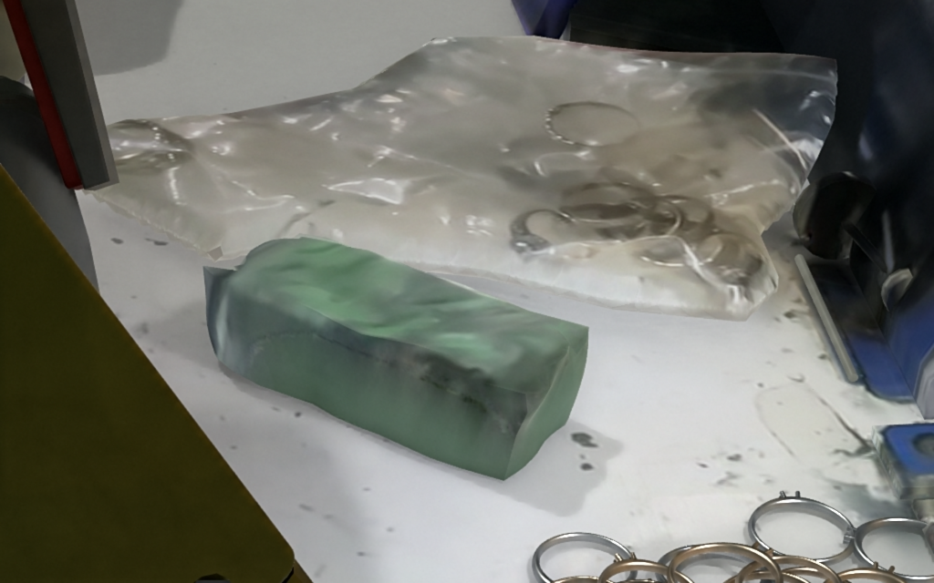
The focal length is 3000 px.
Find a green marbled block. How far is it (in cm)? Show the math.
Position in the image: (412, 382)
Opposite edges: (205, 286), (569, 413)
Apparent size = sqrt((569 - 205)**2 + (413 - 286)**2) = 386 px
Real size ~ 7.6 cm
Depth = focal length * real size / apparent size = 3000 * 7.6 / 386 = 59.1 cm
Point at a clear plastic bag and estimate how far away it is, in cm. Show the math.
Position in the image: (622, 178)
Opposite edges: (110, 124), (800, 191)
Apparent size = sqrt((800 - 110)**2 + (191 - 124)**2) = 693 px
Real size ~ 15.3 cm
Depth = focal length * real size / apparent size = 3000 * 15.3 / 693 = 66.2 cm
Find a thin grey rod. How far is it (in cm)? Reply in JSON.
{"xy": [824, 311], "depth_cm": 63.1}
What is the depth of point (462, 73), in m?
0.693
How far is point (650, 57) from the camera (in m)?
0.699
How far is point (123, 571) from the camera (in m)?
0.231
